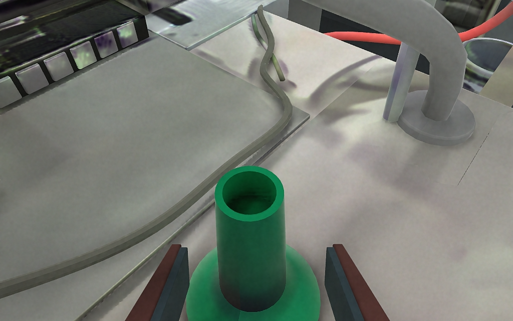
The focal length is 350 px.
point [404, 116] up/down offset (gripper frame) (cm): up: 4.7
point [102, 23] or point [460, 55] nearest fingertips: point [460, 55]
lateral move to align with point [404, 116] (cm): right: 11.4
point [404, 116] camera depth (cm): 27.5
